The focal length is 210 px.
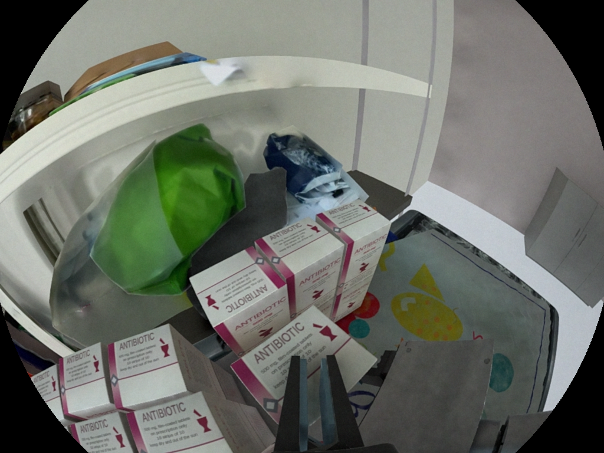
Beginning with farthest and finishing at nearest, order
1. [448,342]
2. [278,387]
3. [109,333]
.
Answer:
[109,333] → [448,342] → [278,387]

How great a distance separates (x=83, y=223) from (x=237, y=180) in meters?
0.275

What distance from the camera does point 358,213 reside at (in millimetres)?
245

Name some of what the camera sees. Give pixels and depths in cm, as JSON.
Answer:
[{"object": "green plastic bag", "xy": [157, 225], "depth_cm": 20.2}, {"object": "blue bag", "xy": [317, 180], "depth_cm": 47.7}]

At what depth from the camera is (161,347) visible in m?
0.117

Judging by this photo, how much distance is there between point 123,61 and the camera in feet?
0.533

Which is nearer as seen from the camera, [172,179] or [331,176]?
[172,179]

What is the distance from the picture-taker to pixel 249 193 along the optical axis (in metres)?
0.397

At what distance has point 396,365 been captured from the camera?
5.38 inches

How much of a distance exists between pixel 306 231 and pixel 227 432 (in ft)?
0.628

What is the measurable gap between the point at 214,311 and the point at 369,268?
20.0cm

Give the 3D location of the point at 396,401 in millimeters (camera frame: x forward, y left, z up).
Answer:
(108, -68, -126)

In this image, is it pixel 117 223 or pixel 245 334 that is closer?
pixel 245 334

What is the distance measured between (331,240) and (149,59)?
1.170ft

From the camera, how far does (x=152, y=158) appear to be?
25.2cm

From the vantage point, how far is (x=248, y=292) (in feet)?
0.534

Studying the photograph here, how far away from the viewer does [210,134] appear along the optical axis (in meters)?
0.345

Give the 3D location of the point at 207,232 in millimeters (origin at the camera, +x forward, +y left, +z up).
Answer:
(249, 117, -7)
